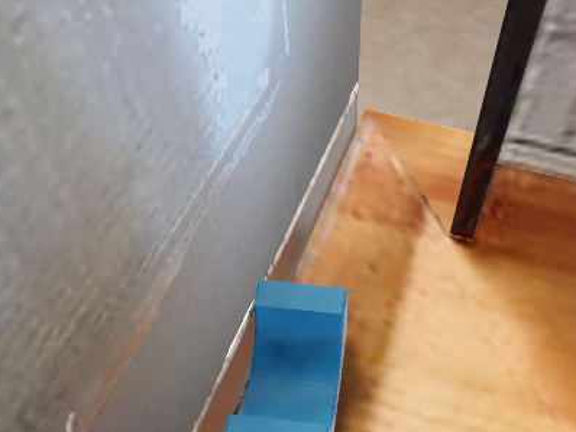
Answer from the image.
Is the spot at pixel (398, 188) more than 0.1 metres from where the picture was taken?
yep

